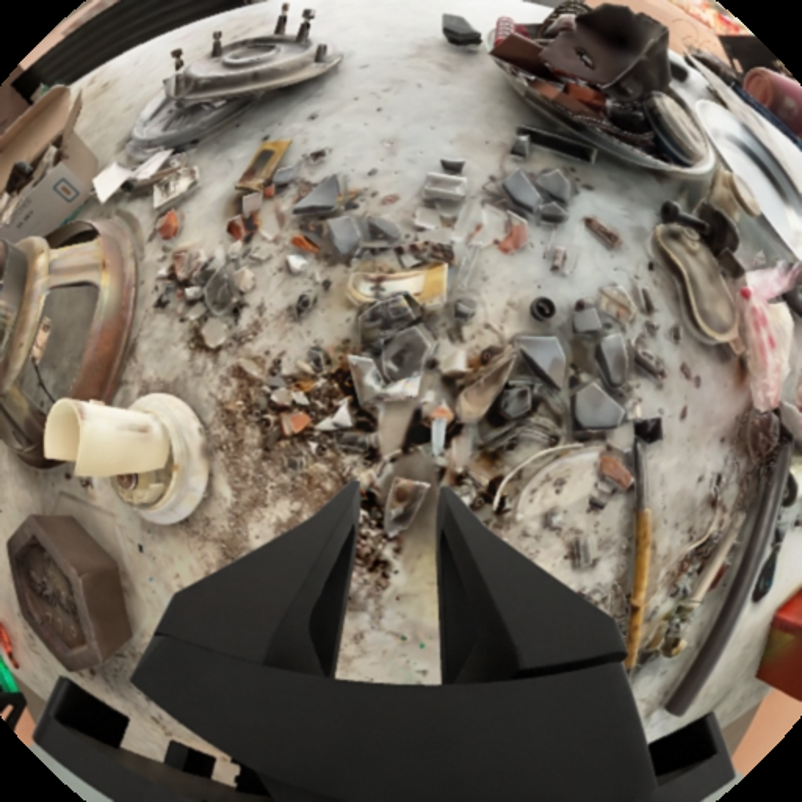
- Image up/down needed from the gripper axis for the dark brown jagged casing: Up
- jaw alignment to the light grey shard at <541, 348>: Right by 70 mm and up by 30 mm
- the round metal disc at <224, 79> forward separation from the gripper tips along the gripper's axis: 171 mm
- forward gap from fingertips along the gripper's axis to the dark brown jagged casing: 153 mm
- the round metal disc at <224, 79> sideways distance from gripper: Left by 145 mm
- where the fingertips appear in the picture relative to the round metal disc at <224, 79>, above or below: Below
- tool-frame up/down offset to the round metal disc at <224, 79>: Up by 235 mm
